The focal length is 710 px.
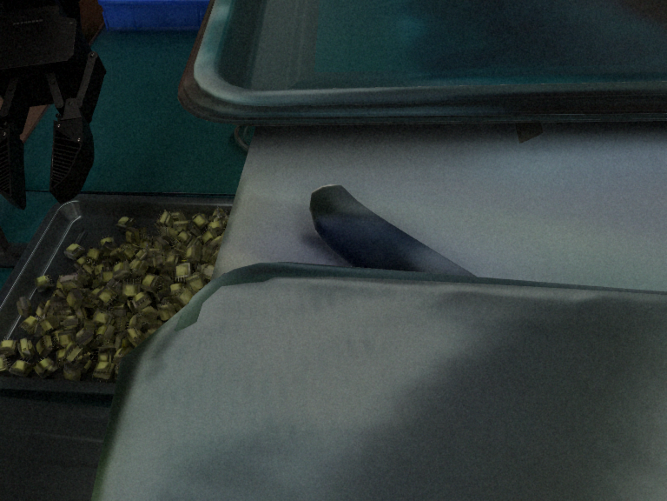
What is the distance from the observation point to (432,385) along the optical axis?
0.224m

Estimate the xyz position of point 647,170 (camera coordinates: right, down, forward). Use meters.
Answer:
(0.153, -0.039, 0.347)

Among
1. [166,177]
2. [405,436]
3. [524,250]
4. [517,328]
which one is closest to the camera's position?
[405,436]

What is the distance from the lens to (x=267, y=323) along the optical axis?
9.88 inches

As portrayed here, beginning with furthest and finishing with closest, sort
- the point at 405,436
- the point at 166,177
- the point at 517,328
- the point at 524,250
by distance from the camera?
the point at 166,177 > the point at 524,250 > the point at 517,328 > the point at 405,436

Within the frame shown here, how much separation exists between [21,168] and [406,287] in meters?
0.417

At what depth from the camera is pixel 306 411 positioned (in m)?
0.219

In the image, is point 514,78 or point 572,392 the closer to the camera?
point 572,392

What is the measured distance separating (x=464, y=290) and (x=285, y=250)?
0.091 meters

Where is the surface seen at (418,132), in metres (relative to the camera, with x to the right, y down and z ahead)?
(0.045, -0.063, 0.379)

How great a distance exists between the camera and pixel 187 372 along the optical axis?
23.7 centimetres

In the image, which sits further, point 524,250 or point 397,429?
point 524,250

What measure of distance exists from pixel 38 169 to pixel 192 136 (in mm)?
212

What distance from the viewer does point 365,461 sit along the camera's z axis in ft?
0.671

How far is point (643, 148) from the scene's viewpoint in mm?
361

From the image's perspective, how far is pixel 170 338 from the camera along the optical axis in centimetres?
25.3

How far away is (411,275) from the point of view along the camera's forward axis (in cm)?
27.2

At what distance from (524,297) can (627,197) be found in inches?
4.47

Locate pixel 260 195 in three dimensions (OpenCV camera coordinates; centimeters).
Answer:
(-3.5, -2.7, 34.5)

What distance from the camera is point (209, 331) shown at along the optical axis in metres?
0.252

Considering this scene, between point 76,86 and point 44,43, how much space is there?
0.041m

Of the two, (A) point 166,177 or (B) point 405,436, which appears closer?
(B) point 405,436

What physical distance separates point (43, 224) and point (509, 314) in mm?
733
